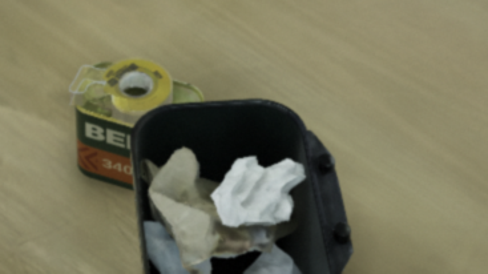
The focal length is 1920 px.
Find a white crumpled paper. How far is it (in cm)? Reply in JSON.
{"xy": [258, 185], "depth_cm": 133.0}
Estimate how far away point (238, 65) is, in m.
1.639
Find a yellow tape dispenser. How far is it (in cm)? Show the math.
Location: (121, 73)
Opposite edges: (69, 91), (172, 91)
Span in the image = 172 - 69 = 103 px
Real span ~ 8.0 cm
Distance from the camera = focal length * real span / span in the image = 1920 * 8.0 / 103 = 149.1 cm
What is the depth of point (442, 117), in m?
1.603
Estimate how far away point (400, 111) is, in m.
1.607
